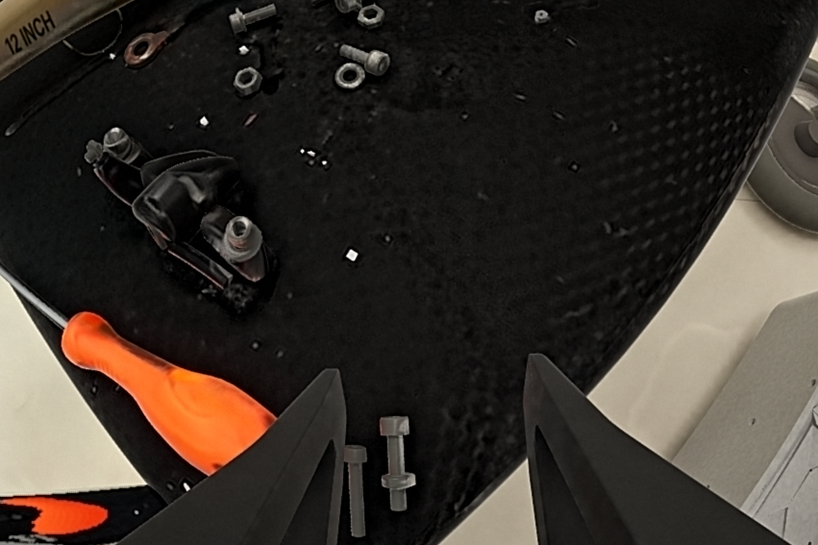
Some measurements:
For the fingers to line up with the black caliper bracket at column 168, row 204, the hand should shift 9 centimeters to the left.
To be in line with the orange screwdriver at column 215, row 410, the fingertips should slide 7 centimeters to the left.
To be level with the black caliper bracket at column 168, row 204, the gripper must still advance 7 centimeters.
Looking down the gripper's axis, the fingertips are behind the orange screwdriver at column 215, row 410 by 3 centimeters.
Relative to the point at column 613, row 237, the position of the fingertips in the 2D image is lower.
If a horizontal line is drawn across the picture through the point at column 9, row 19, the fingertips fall below it.
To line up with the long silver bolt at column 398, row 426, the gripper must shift left.
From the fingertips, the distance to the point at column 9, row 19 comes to 25 centimeters.
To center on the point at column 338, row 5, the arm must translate left.
